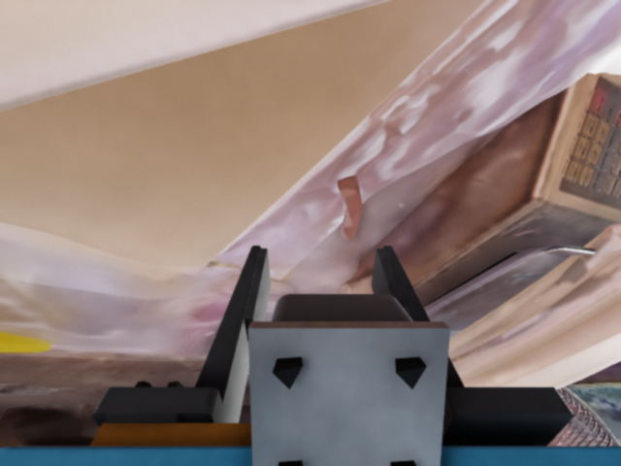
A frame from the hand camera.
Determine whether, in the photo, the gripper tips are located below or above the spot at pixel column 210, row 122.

below

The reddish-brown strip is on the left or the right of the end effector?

right

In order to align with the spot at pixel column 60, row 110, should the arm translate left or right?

left

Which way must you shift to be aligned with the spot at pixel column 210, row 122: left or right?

left

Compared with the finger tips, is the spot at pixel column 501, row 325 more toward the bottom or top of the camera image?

bottom

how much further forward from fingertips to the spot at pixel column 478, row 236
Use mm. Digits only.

89

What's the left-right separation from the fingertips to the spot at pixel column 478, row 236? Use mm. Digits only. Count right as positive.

+130

